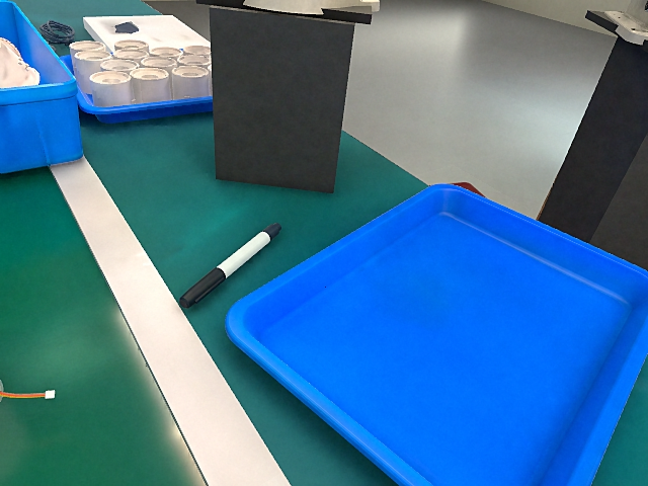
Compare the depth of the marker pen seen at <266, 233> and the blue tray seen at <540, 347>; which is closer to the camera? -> the blue tray
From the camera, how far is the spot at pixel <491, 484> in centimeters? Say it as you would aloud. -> thirty centimetres
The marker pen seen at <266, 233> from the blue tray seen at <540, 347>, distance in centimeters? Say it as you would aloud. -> twenty-six centimetres
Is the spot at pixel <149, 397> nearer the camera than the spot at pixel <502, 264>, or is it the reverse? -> the spot at pixel <149, 397>
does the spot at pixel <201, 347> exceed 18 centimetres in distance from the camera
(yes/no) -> yes
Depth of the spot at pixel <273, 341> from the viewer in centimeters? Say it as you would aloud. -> thirty-seven centimetres
